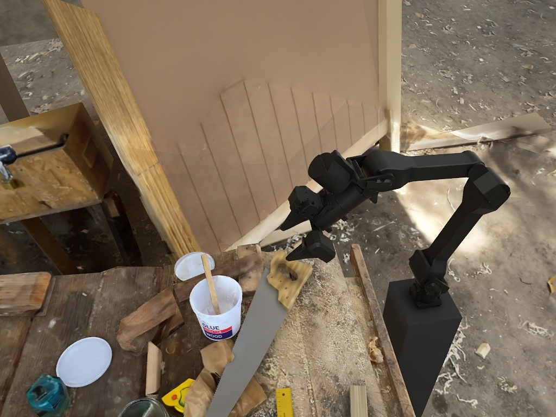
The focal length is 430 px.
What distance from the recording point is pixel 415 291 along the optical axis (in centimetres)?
108.4

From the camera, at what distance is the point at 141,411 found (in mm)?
863

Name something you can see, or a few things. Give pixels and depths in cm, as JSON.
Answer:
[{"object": "brown wooden block", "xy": [151, 328], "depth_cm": 102.2}, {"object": "light wooden strip", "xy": [358, 393], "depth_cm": 92.4}, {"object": "handsaw", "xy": [262, 309], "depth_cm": 107.9}, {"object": "white plastic lid", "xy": [96, 354], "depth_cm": 103.8}]

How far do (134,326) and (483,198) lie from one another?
0.83 m

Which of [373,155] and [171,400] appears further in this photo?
[171,400]

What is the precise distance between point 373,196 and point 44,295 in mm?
893

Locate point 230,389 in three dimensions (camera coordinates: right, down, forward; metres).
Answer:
(-0.101, 0.384, 0.916)

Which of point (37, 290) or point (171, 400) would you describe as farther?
point (37, 290)

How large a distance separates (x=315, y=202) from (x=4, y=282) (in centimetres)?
90.8

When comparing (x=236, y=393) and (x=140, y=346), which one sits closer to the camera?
(x=236, y=393)

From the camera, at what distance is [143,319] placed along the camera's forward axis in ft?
3.42

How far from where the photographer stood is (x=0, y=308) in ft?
3.65

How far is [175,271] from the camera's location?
1.22 metres

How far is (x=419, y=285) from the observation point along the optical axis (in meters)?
1.03

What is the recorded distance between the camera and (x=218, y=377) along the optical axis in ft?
3.12

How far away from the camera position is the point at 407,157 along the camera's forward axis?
0.83 m

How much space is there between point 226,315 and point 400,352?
0.50 metres

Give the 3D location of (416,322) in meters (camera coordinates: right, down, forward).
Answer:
(0.345, 0.283, 1.075)
